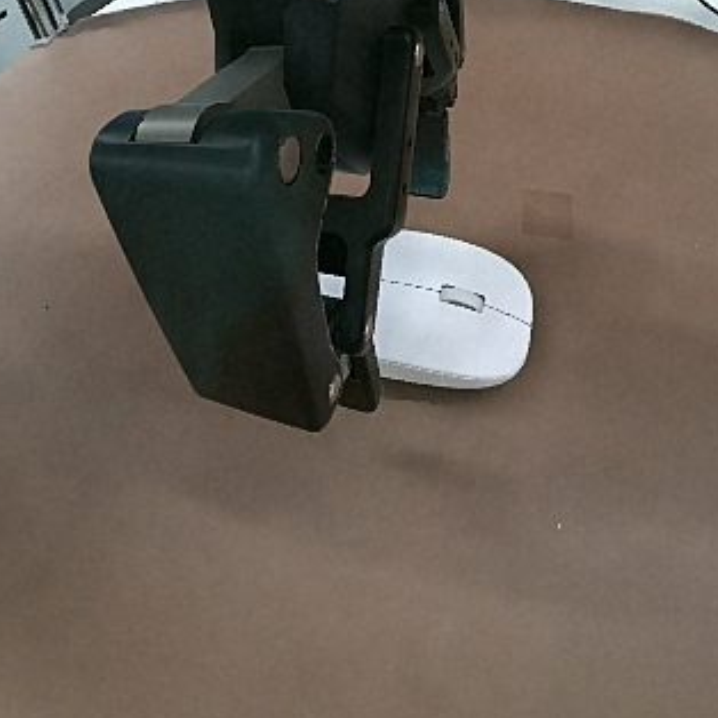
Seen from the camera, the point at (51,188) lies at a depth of 285 mm.
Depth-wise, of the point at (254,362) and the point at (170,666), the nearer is the point at (254,362).
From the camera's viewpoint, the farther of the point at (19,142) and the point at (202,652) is the point at (19,142).
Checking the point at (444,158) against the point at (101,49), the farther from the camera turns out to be the point at (101,49).
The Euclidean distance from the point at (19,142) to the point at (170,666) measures 417 mm.
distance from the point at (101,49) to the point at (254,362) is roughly 547 mm
